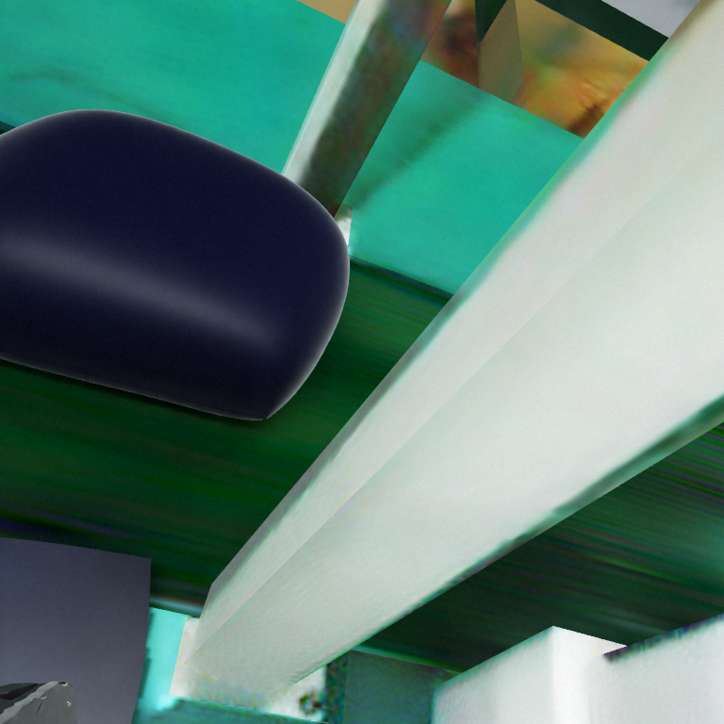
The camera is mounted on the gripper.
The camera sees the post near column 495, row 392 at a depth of 181 mm.
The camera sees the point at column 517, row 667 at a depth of 384 mm.
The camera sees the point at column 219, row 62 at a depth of 718 mm.
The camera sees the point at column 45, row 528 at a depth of 422 mm.
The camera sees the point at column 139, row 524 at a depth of 446 mm.
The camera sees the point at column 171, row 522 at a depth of 455 mm.
